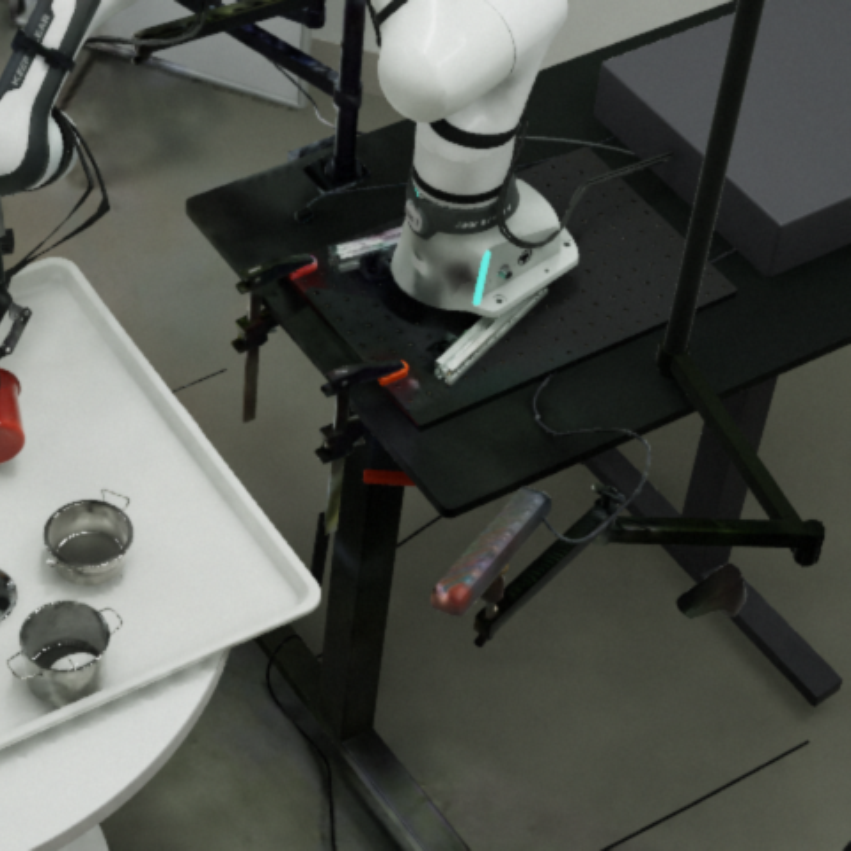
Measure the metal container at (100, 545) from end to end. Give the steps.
Physical span ≈ 9.7 cm
Edge pixels: (46, 544), (132, 533)
Span in the image = √((132 - 46)² + (544 - 533)²) = 87 px
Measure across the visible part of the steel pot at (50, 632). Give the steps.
Physical span ≈ 11.3 cm
Edge pixels: (47, 703), (76, 601)
Span in the image = √((76 - 47)² + (703 - 601)²) = 106 px
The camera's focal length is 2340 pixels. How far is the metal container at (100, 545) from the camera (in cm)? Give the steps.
Distance from the camera = focal length × physical span / span in the image = 2340 × 9.7 / 87 = 260.9 cm
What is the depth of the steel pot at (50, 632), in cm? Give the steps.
Distance from the camera = focal length × physical span / span in the image = 2340 × 11.3 / 106 = 249.5 cm
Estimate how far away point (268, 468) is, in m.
3.75
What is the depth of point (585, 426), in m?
2.67
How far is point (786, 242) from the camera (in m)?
2.81
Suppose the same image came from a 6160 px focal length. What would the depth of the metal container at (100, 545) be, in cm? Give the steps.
Distance from the camera = focal length × physical span / span in the image = 6160 × 9.7 / 87 = 686.8 cm
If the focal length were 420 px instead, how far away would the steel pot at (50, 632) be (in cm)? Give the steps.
Distance from the camera = focal length × physical span / span in the image = 420 × 11.3 / 106 = 44.8 cm
